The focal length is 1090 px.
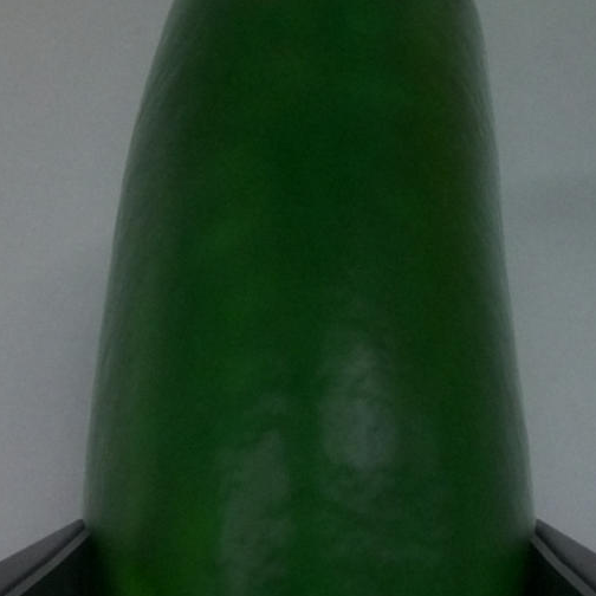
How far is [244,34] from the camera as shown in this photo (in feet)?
0.37

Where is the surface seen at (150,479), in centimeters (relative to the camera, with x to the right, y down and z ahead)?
(-1.3, 1.6, 9.4)

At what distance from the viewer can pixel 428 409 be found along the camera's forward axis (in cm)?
9.1

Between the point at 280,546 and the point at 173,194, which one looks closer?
the point at 280,546

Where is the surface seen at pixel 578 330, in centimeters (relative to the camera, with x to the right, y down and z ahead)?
(4.8, 0.6, 18.5)

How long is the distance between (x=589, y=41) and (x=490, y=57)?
19mm

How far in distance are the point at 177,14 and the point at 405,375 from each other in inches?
2.23

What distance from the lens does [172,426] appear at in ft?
0.31

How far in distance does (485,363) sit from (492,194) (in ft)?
0.08

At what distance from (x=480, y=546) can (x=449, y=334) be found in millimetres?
19

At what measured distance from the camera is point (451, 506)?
88 millimetres

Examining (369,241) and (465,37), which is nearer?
(369,241)

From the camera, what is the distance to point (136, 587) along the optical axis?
0.09 meters

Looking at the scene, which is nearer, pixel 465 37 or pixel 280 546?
pixel 280 546

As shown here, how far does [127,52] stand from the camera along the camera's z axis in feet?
0.72

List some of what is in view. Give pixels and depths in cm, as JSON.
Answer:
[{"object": "green cucumber", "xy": [259, 256], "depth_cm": 9.6}]

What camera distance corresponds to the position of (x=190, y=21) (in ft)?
0.40

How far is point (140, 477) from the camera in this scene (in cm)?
9.6
